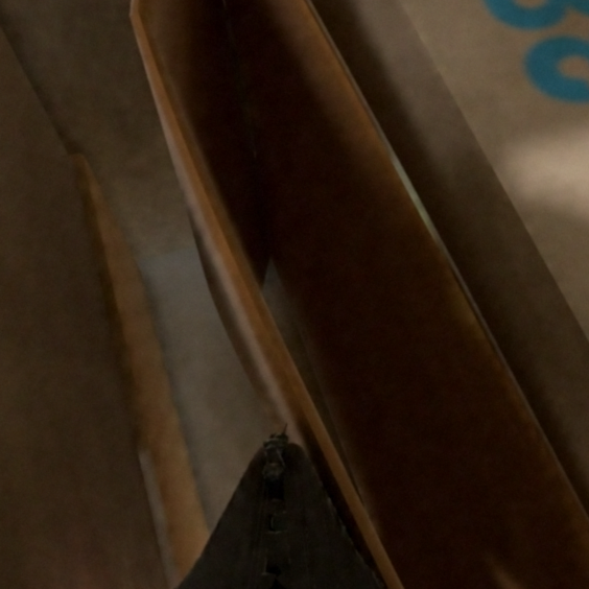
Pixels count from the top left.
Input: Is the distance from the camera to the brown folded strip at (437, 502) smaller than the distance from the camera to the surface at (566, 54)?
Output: no
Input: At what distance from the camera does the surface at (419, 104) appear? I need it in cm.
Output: about 15.1 centimeters
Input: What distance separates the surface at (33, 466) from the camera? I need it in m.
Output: about 0.128 meters
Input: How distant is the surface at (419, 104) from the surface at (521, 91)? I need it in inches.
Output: about 1.0 inches
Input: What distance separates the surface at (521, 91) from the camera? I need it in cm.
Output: about 13.5 centimeters
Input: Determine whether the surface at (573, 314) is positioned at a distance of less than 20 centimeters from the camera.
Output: yes
